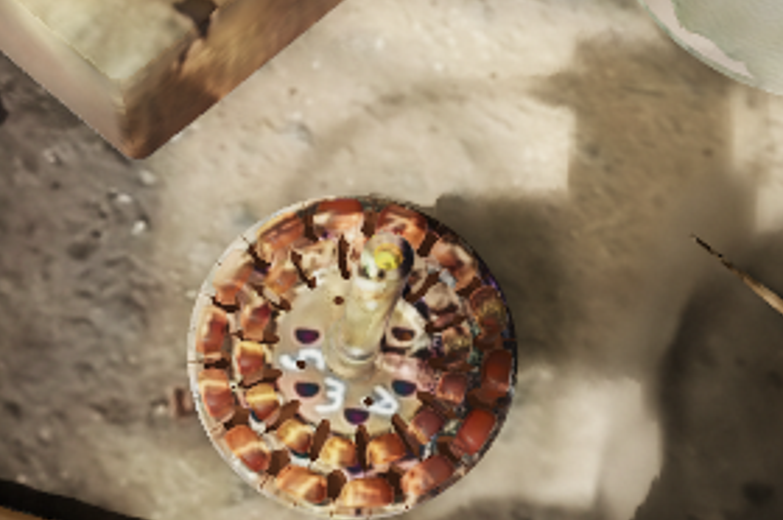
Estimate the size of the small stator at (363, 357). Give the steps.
Actual size: about 13.1 cm
Opposite edges: (187, 357), (516, 357)
Apparent size = 516 - 187 = 329 px
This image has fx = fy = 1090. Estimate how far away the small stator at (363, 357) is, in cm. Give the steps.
Depth = focal length * actual size / apparent size = 1090 * 13.1 / 329 = 43.4 cm
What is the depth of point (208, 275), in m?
0.44
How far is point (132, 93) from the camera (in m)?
0.41
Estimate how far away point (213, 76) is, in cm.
44.6
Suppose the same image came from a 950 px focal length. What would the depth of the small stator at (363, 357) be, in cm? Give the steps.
Depth = focal length * actual size / apparent size = 950 * 13.1 / 329 = 37.8 cm
